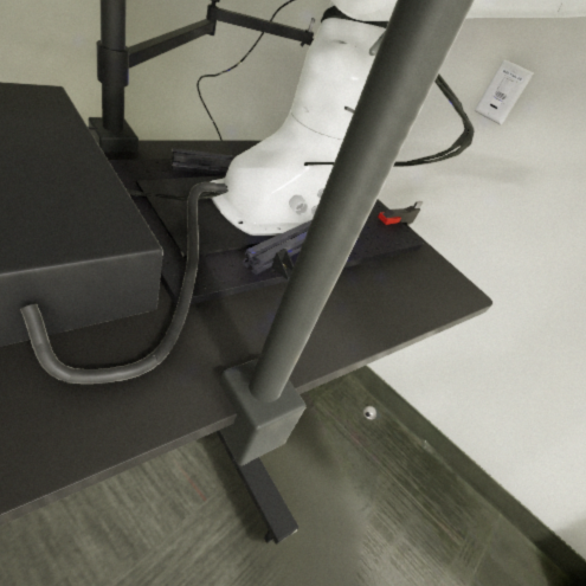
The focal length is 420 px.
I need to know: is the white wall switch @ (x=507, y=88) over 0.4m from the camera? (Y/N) Y.
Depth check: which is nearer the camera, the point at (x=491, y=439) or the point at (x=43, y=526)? point at (x=43, y=526)
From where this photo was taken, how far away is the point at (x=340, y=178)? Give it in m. 0.24
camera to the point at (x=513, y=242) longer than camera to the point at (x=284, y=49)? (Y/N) N.
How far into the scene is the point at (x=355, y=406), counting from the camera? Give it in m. 1.55
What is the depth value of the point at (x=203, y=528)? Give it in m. 1.12
